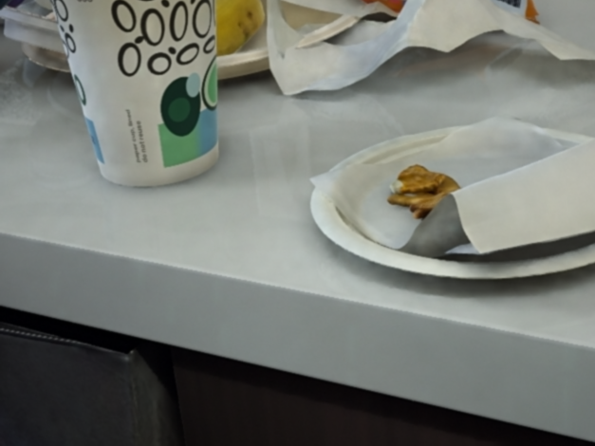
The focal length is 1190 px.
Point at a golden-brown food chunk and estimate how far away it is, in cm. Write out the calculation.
Location: (408, 184)
Opposite edges: (394, 180), (444, 176)
Size in pixels = √((444 − 394)² + (180 − 176)²) = 50 px
Physical size ≈ 2.2 cm
Distance = focal length × physical size / size in pixels = 1190 × 2.2 / 50 = 52.4 cm
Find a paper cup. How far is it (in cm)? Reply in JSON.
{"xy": [146, 54], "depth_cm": 54.0}
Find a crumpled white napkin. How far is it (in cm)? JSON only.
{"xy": [437, 25], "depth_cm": 64.5}
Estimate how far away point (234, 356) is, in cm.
50.2
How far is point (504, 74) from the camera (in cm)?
68.4
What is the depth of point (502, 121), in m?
0.574
